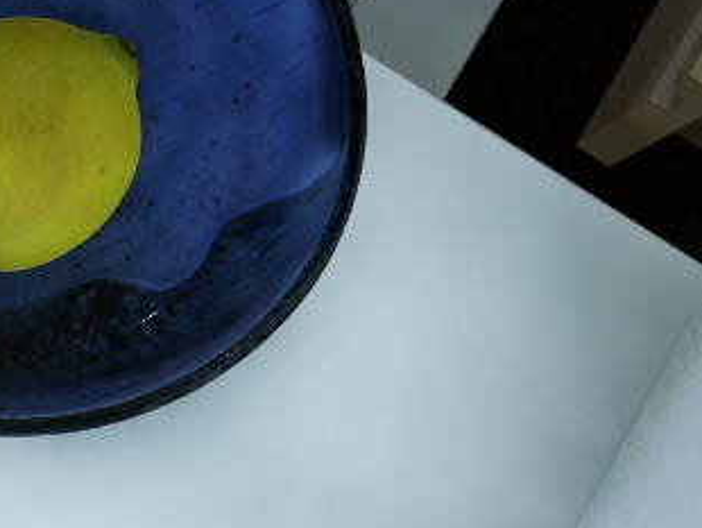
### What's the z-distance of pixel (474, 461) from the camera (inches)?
23.8 inches.

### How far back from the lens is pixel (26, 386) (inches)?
21.5 inches.

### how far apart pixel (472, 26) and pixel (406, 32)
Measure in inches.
1.1 inches.

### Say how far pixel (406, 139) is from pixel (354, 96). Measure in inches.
2.7 inches.

